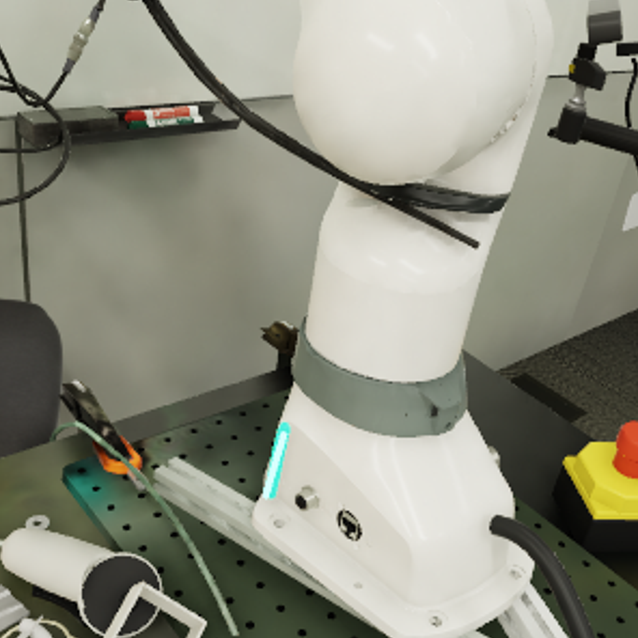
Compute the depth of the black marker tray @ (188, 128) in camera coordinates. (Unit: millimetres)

That's 1258 mm.

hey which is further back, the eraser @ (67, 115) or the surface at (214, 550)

It's the eraser @ (67, 115).

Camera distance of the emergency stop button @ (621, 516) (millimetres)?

Maybe 638 mm.

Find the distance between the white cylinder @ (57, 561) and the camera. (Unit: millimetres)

That's 539 mm.

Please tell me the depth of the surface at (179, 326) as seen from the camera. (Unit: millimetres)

1543 mm, roughly.

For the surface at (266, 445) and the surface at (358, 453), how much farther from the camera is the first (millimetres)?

I'd say 177 mm.

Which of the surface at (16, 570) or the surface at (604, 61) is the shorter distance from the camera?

the surface at (16, 570)

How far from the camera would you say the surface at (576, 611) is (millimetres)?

Estimated at 471 mm.

